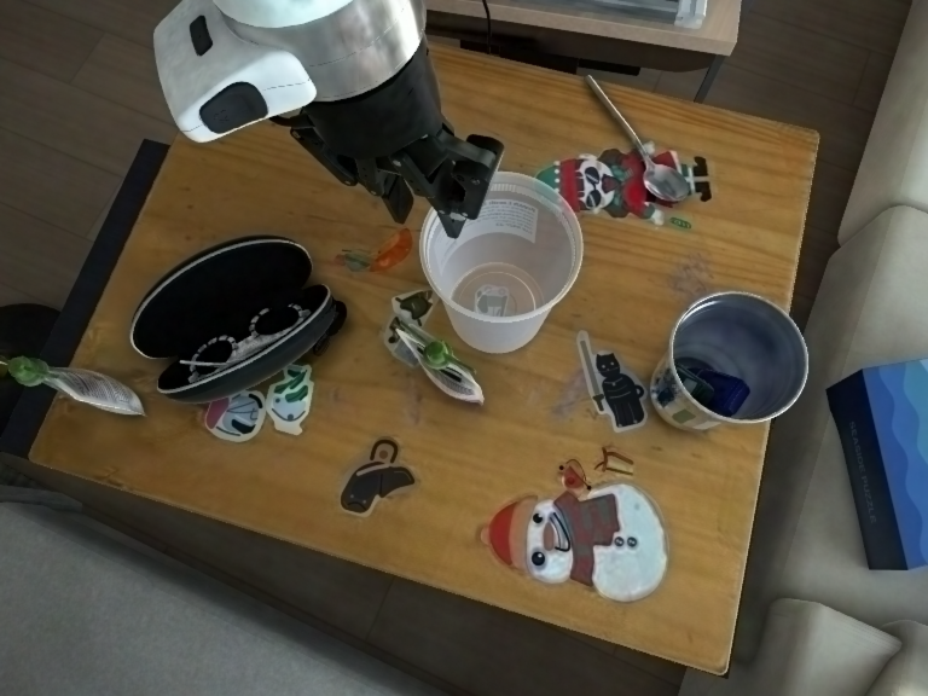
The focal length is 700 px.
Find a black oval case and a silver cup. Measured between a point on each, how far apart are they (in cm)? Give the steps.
Black oval case: at (163, 320), depth ≈ 61.0 cm
Silver cup: at (715, 331), depth ≈ 55.7 cm
Offset in the image plane ≈ 46.5 cm
Depth offset = 61.0 - 55.7 = 5.3 cm
Straight-line distance = sqrt(offset in the image plane^2 + depth offset^2) = sqrt(46.5^2 + 5.3^2) = 46.8 cm
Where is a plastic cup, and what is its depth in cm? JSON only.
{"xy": [492, 277], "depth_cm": 63.5}
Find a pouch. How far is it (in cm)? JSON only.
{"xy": [108, 396], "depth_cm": 55.6}
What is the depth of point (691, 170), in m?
0.664
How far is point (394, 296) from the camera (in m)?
0.635
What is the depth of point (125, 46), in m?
1.854
